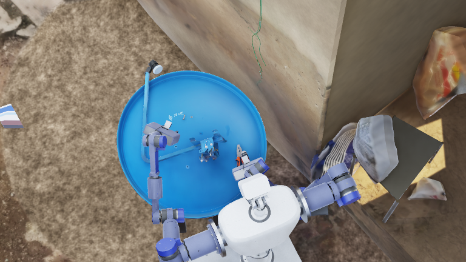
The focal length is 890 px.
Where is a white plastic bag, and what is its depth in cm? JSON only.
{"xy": [421, 187], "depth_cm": 486.6}
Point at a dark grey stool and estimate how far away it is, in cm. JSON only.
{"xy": [416, 157], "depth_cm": 454.4}
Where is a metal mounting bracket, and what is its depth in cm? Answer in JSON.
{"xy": [213, 147], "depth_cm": 411.7}
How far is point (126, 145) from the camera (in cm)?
433.0
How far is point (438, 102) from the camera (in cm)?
493.1
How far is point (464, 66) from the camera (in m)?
4.724
